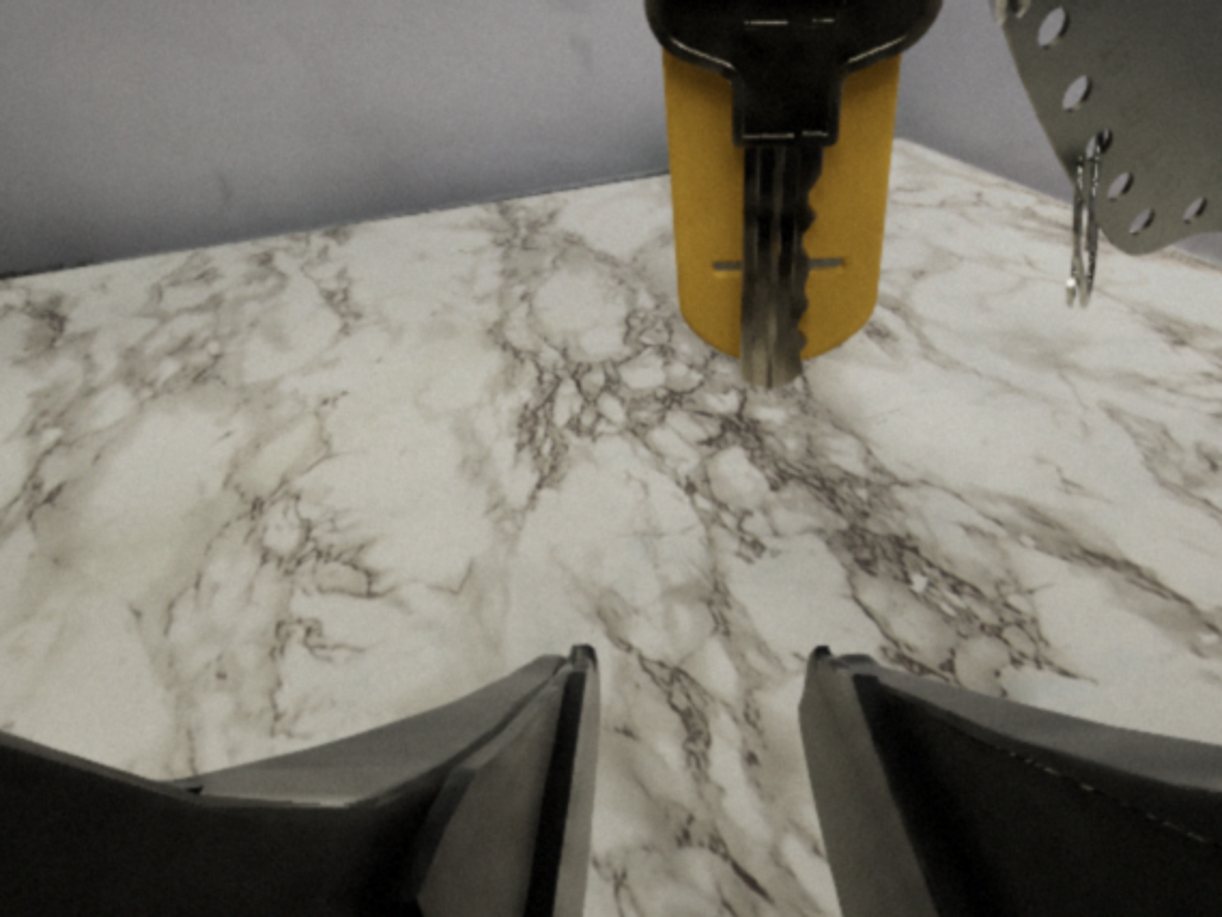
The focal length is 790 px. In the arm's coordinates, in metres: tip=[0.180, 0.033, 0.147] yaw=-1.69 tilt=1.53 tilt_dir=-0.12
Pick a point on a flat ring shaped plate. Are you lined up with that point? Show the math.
Flat ring shaped plate: at (1216, 85)
Spot straight below the gripper: below the picture
Error right in the picture ~ 0.065 m
Error up in the picture ~ 0.035 m
Picture right, in the arm's axes = (cos(yaw), sin(yaw)) = (cos(-1.69), sin(-1.69)) = (-0.119, -0.993)
Picture up, in the arm's axes = (-sin(yaw), cos(yaw)) = (0.993, -0.119)
Move = error right * picture right + error up * picture up = 0.065 * (-0.119, -0.993) + 0.035 * (0.993, -0.119) = (0.027, -0.069) m
Goal = tip + move = (0.180, 0.033) + (0.027, -0.069) = (0.207, -0.036) m
Distance to move = sqrt(0.027**2 + (-0.069)**2) = 0.074 m
Lined up (within 0.02 m)? 0.074 >= 0.02, so no
